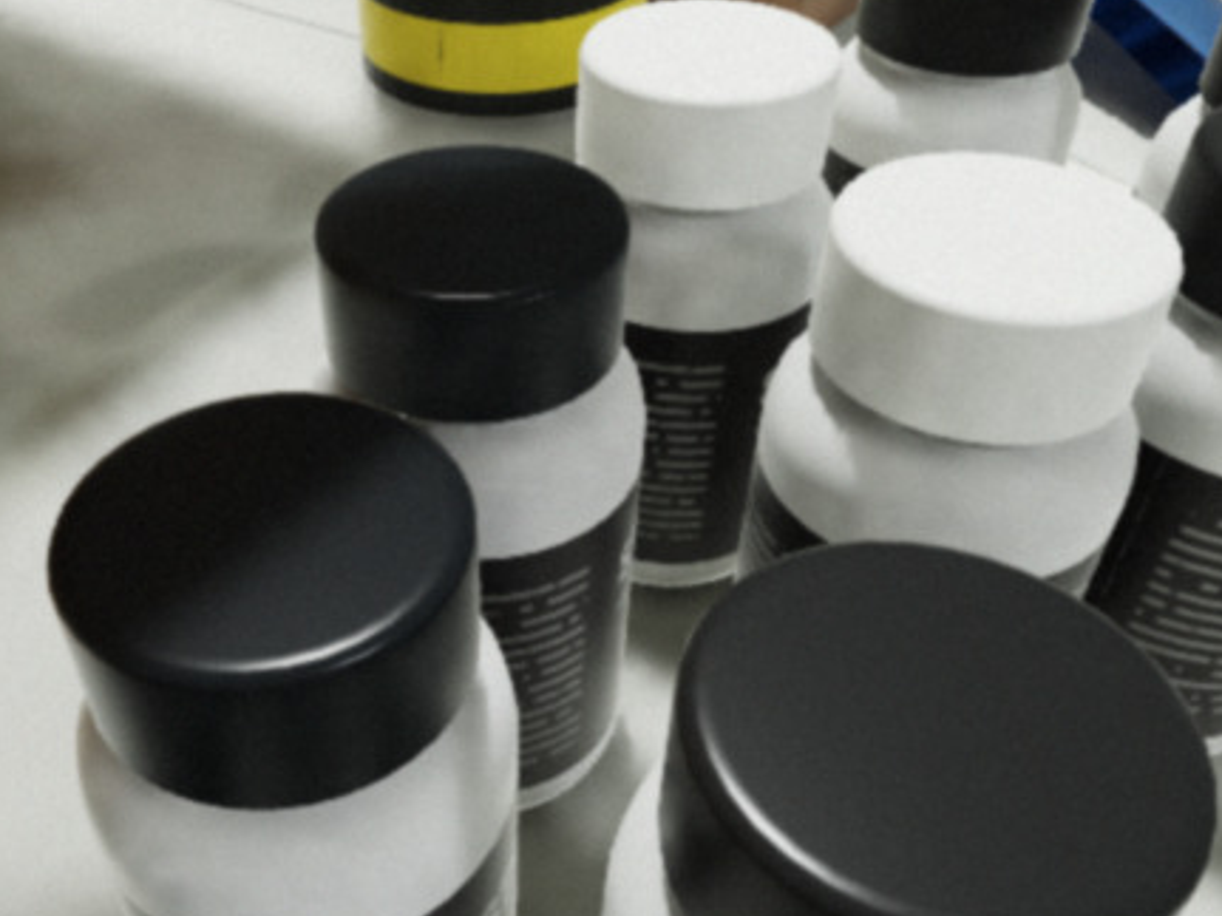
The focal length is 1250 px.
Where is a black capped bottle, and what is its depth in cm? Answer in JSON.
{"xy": [270, 537], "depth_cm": 11.6}
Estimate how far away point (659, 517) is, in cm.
23.2
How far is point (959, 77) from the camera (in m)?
0.228
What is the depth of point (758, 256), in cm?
19.7
